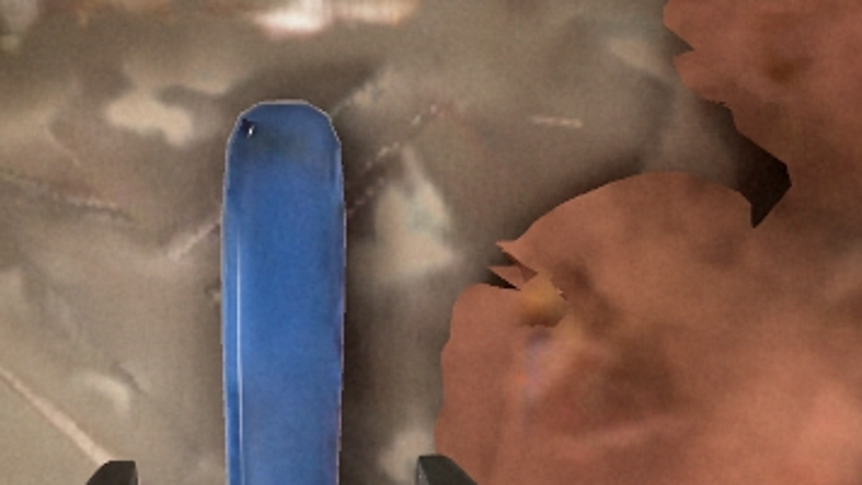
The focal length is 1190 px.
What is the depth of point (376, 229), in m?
0.160
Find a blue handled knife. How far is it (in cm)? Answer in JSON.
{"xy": [277, 403], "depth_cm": 15.3}
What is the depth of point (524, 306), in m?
0.156
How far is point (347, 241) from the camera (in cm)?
16.0
